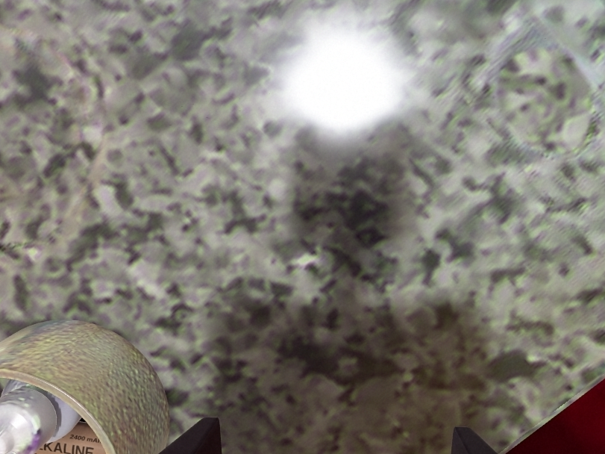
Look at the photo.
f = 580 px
Along the gripper's pointing direction, pixel column 323, row 343 lies ahead of the fingertips by 108 mm.
Along the gripper's pointing direction, pixel column 518, row 381 lies ahead of the fingertips by 105 mm.
Centering the tool tip on pixel column 518, row 381 calls for a sideways translation of 70 mm to the right.
